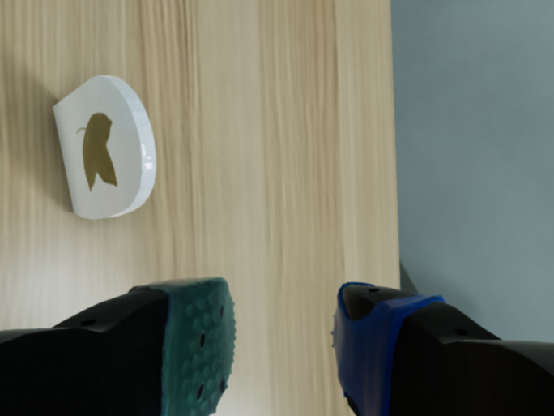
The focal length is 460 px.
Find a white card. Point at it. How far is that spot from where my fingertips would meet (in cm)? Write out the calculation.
Where the fingertips would meet: pixel (287, 297), depth: about 10.8 cm
White card: pixel (100, 133), depth: about 20.3 cm
Ahead = object depth - fingertip depth = 20.3 - 10.8 = 9.5 cm
Right of the fingertips: about -8.6 cm
Down from the fingertips: about -5.9 cm
Total distance = sqrt(ahead^2 + right^2 + down^2) = sqrt(9.5^2 + (-8.6)^2 + (-5.9)^2) = 14.1 cm
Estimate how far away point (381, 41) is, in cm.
41.9
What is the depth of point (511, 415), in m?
0.05
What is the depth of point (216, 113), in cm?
30.4
